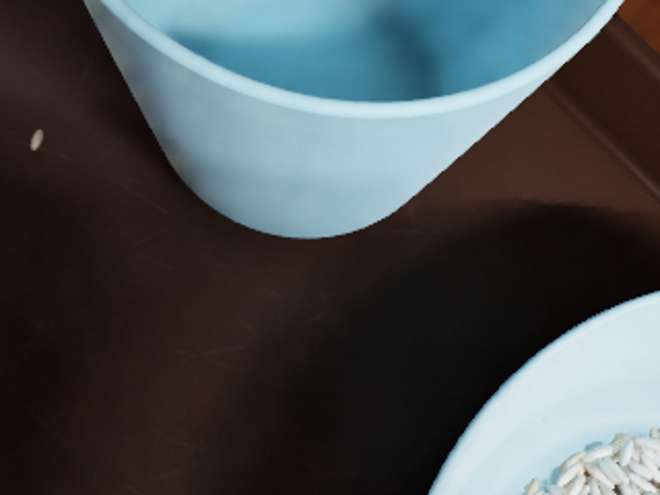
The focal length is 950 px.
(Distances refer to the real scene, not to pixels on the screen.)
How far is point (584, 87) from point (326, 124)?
0.108 m

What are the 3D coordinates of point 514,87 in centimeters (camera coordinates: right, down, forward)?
(2.1, -1.8, 10.5)

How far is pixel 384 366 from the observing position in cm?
18.1

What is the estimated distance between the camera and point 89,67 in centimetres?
19.1

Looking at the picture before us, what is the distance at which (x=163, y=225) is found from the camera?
0.184 metres

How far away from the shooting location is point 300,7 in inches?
7.71

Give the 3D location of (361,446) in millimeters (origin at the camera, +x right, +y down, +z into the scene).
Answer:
(6, 37, 177)

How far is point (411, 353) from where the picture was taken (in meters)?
0.182

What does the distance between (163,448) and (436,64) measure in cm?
9.0

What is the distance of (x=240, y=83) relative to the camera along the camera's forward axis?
102mm

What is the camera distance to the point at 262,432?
0.175 m

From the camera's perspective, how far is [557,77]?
199mm

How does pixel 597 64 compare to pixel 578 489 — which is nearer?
pixel 578 489

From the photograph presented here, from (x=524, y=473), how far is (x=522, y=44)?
7.9 centimetres

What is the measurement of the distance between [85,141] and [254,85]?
9.4 centimetres

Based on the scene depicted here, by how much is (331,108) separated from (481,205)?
96 mm

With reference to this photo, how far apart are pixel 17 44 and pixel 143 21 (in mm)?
99

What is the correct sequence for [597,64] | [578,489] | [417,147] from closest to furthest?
[417,147], [578,489], [597,64]

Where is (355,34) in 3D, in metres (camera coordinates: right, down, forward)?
(0.005, -0.043, 0.196)

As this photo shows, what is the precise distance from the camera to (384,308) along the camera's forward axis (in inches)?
7.25

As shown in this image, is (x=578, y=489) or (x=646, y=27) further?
(x=646, y=27)

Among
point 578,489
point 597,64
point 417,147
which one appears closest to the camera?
point 417,147

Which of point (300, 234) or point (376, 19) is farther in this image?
point (376, 19)
